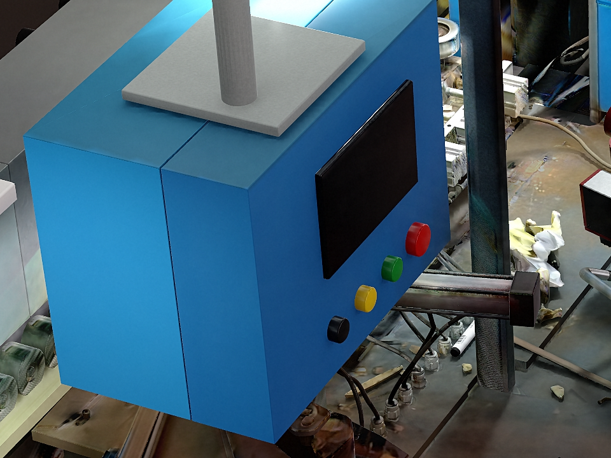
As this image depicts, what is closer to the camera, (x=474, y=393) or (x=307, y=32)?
(x=307, y=32)

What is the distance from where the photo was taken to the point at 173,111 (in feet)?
10.575

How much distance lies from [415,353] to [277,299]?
0.932 metres

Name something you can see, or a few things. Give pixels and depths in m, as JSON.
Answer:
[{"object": "flat wooden stick", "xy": [549, 357], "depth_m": 4.090}, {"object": "pneumatic cylinder", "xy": [458, 291], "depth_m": 3.765}, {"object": "grey steel post", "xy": [487, 118], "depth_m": 3.808}]

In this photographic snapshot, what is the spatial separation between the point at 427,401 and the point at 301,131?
92.9 cm

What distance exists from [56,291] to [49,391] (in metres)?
0.386

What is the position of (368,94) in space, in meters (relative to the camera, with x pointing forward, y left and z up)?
(3.298, -0.070, 0.151)

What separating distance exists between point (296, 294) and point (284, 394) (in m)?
0.115

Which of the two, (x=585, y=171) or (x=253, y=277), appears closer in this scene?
(x=253, y=277)

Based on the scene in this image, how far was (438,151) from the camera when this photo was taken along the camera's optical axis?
350.2 cm

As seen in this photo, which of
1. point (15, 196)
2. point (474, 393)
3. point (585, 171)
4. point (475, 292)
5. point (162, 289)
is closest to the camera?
point (15, 196)

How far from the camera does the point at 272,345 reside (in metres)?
3.223

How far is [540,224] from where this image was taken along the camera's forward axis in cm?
436.7

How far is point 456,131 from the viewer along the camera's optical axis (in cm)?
426.1

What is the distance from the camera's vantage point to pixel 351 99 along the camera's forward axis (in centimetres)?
326.4

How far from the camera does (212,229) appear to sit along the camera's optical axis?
3.150 meters

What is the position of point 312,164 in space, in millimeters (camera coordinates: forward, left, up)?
(3212, -7, 70)

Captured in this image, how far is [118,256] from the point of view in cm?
324.4
